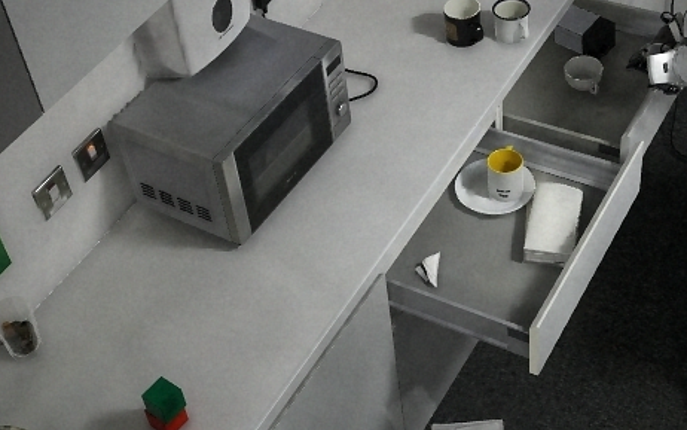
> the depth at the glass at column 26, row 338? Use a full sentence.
Looking through the camera, the glass at column 26, row 338 is about 2.26 m away.
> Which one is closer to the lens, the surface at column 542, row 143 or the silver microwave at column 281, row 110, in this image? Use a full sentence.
When the surface at column 542, row 143 and the silver microwave at column 281, row 110 are compared by distance to the camera, the closer is the silver microwave at column 281, row 110.
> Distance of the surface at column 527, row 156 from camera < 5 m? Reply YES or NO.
YES
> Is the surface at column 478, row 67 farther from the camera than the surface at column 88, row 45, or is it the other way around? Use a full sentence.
When the surface at column 478, row 67 and the surface at column 88, row 45 are compared by camera distance, the farther is the surface at column 478, row 67.
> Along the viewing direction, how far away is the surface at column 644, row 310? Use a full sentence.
From the lens, the surface at column 644, row 310 is about 3.35 m away.
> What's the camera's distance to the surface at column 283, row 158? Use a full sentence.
As far as I can tell, the surface at column 283, row 158 is 2.46 m from the camera.
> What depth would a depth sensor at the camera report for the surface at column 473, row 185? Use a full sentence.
In camera coordinates, the surface at column 473, row 185 has a depth of 2.79 m.
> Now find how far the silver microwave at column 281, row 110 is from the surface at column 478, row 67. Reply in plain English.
Straight-line distance, the surface at column 478, row 67 to the silver microwave at column 281, row 110: 0.62 m.
